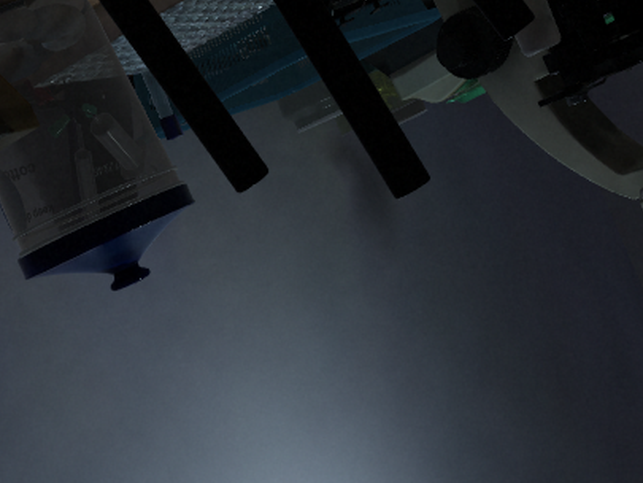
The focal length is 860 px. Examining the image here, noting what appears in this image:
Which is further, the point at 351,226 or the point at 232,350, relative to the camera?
the point at 351,226

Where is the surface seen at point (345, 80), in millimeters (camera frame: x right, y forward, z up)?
(4, 158, 29)

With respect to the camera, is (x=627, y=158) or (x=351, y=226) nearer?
(x=627, y=158)

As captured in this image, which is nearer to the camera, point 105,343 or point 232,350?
point 105,343

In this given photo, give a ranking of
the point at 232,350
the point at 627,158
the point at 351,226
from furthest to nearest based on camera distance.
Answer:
the point at 351,226
the point at 232,350
the point at 627,158

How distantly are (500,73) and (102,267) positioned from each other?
38.0 centimetres

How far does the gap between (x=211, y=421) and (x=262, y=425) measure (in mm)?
80

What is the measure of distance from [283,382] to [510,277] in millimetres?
866

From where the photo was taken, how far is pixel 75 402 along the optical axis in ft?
2.251

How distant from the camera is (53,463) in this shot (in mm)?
649

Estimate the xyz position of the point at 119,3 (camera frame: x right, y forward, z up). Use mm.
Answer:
(-37, 156, 44)

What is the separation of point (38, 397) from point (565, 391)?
1.314 meters

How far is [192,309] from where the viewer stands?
0.851 metres

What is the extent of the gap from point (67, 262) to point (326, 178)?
732 mm

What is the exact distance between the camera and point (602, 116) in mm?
733

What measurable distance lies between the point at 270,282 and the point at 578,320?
47.64 inches

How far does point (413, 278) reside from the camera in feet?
4.325

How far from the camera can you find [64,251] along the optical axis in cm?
46.9

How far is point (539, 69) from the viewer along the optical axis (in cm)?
69.3

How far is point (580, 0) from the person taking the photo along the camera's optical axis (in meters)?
0.616

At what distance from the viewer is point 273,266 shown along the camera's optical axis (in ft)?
3.285

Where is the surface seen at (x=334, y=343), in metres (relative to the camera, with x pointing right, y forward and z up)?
(0.015, 1.058, -0.125)

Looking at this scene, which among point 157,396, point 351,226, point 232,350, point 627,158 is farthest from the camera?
point 351,226
